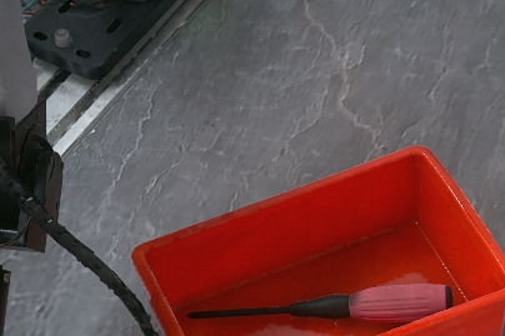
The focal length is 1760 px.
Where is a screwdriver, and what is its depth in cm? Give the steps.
Position in the image: (364, 304)
Edge pixels: (186, 315), (453, 300)
Span in pixels = √((453 - 186)² + (315 - 300)²) = 267 px
True span ≈ 16.5 cm
Distance from the camera = focal length · true span / span in pixels = 1760 · 16.5 / 267 = 108.8 cm
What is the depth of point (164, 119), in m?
1.196
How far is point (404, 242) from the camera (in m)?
1.122
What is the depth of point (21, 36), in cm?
92.6
